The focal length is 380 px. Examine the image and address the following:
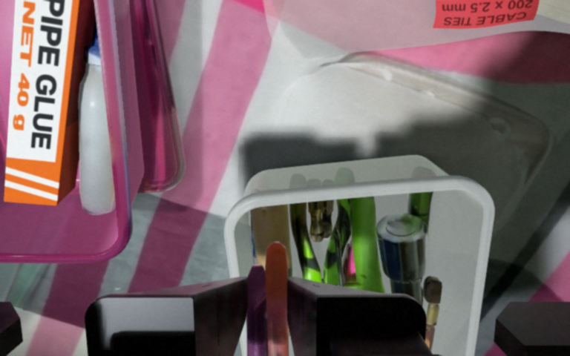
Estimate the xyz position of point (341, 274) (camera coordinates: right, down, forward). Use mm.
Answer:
(41, 70, 279)

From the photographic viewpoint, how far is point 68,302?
306 millimetres

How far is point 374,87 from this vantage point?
0.253 meters

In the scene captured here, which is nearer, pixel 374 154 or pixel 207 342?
pixel 207 342

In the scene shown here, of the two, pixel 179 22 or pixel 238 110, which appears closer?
pixel 179 22

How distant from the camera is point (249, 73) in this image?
245 mm

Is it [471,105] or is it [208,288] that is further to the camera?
[471,105]

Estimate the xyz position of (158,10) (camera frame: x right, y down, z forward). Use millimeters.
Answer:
(-75, -99, 226)

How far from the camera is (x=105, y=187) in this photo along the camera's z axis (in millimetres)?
224

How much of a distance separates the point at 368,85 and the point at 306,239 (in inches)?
4.53

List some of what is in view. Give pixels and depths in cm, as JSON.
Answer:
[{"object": "dark metallic stepped cylinder", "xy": [392, 232], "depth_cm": 25.5}]

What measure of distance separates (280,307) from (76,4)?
0.169 metres

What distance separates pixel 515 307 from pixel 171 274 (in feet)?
0.847

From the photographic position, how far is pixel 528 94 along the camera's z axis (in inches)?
10.22

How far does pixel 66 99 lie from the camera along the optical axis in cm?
19.6

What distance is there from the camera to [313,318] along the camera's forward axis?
0.104m

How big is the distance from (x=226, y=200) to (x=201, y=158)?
0.037 meters

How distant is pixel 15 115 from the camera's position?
7.73 inches
